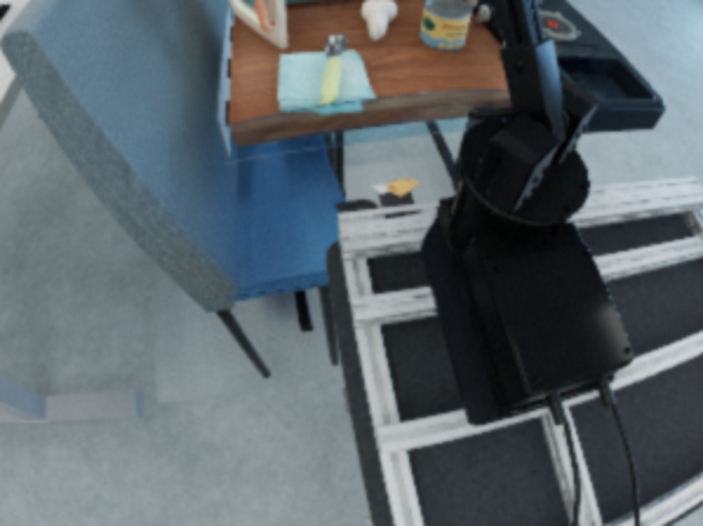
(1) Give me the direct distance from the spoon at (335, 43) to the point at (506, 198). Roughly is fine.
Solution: ~0.39 metres
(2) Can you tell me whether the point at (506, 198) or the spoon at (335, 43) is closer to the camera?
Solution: The point at (506, 198)
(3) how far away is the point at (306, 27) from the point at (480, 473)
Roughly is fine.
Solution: ~0.60 metres
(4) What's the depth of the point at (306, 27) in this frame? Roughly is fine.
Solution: ~0.56 metres
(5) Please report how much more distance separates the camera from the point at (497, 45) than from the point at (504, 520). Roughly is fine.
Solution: ~0.26 metres
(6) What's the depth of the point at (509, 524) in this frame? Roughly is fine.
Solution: ~0.28 metres
